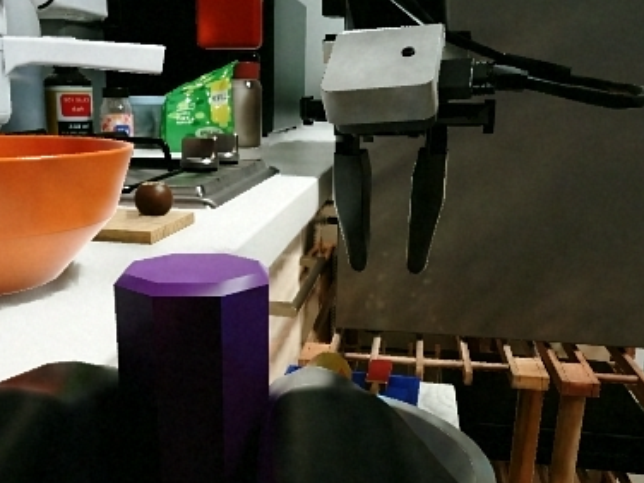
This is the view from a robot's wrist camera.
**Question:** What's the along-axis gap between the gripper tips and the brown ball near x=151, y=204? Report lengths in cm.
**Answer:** 37.6 cm along the approach axis.

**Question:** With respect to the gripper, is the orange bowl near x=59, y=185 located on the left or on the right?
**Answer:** Left, I think.

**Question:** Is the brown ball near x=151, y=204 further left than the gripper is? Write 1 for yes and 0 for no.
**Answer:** 1

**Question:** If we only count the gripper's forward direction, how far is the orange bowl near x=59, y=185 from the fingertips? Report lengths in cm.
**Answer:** Around 20.4 cm to go.

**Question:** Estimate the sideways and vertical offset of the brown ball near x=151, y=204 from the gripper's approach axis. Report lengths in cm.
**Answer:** It's 7.2 cm left and 4.0 cm down in the gripper's frame.

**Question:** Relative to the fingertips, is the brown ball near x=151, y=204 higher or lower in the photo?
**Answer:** The brown ball near x=151, y=204 is higher in the photo.

